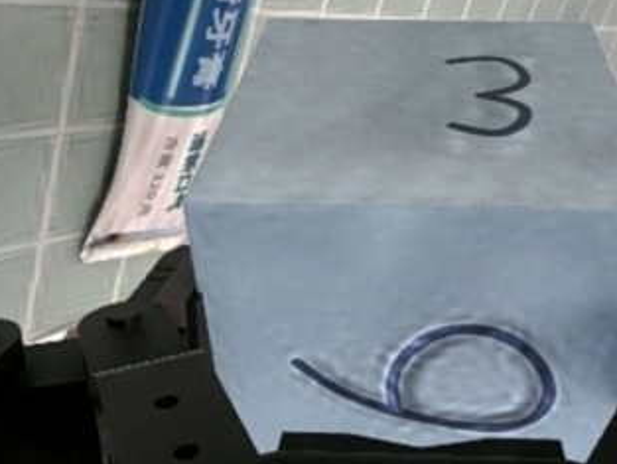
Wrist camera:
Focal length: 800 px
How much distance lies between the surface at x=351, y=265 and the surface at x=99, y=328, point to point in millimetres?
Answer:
35 mm
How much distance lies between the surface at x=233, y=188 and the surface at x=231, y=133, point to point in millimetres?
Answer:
16 mm
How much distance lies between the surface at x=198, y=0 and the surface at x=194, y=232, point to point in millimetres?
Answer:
168 mm
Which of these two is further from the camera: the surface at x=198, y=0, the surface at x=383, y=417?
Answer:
the surface at x=198, y=0
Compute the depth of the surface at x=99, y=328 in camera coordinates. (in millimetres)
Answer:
112 mm
